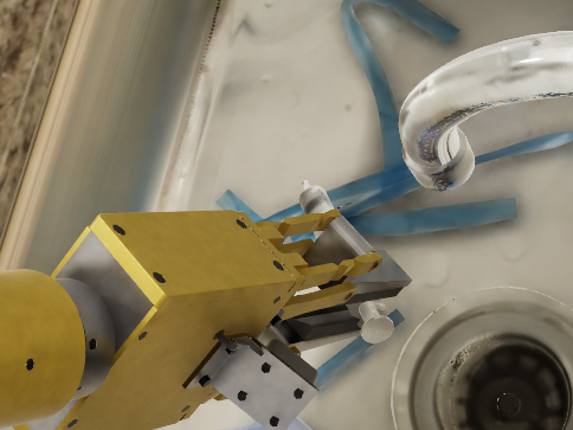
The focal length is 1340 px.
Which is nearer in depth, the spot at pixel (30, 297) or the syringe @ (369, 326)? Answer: spot at pixel (30, 297)
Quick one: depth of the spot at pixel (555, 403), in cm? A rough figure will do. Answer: 70
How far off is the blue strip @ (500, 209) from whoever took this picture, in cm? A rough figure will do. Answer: 72
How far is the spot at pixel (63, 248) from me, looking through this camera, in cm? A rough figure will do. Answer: 71
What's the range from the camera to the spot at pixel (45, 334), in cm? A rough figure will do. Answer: 41
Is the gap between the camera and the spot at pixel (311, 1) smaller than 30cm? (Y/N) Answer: N
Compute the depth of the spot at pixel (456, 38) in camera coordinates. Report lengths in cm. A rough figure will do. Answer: 77
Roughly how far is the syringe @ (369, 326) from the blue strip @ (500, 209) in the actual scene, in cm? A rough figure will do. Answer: 13
